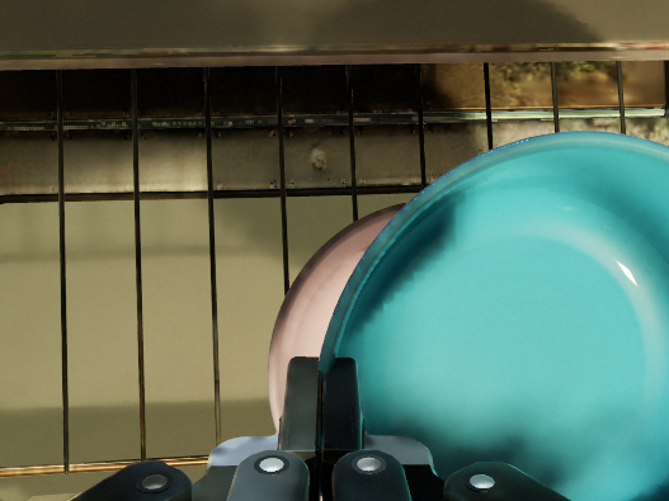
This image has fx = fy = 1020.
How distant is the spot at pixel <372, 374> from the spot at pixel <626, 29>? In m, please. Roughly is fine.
0.12

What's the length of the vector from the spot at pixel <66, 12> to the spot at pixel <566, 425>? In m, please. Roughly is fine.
0.16

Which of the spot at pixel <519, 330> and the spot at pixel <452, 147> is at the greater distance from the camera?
spot at pixel <452, 147>

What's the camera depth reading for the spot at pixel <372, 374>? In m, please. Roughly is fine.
0.24

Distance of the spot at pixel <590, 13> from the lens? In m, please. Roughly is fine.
0.28

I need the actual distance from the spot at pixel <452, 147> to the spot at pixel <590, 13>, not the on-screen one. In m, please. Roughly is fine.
0.18

